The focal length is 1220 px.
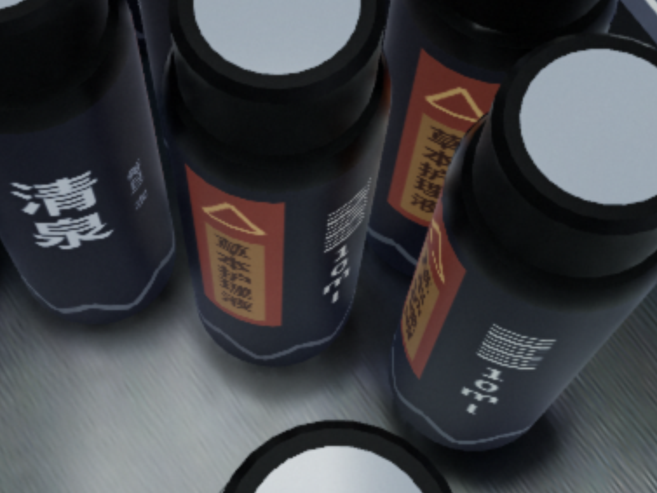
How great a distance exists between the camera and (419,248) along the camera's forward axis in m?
0.242

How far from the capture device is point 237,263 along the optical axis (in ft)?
0.644

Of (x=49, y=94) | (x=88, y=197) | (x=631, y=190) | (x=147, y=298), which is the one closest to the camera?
(x=631, y=190)

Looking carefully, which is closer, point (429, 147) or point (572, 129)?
point (572, 129)

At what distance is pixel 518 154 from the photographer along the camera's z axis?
0.147 metres

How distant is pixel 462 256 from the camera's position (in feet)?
0.547

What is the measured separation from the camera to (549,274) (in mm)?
160

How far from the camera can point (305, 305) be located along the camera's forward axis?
21.6 cm

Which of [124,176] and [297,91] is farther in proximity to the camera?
[124,176]

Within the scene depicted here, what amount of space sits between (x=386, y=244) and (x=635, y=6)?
0.067m

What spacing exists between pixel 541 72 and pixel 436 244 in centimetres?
3.6

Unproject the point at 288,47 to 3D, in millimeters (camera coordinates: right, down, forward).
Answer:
(-5, -25, 151)

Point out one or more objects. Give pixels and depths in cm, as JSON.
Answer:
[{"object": "tall dark bottle", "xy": [267, 288], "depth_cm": 20.4}]

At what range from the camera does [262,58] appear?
0.493 feet

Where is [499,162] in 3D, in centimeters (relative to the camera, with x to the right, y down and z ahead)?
(2.0, -1.0, 14.8)

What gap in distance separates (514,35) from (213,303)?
3.19 inches

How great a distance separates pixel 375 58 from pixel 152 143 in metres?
0.062

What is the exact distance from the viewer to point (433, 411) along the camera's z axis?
0.748 ft
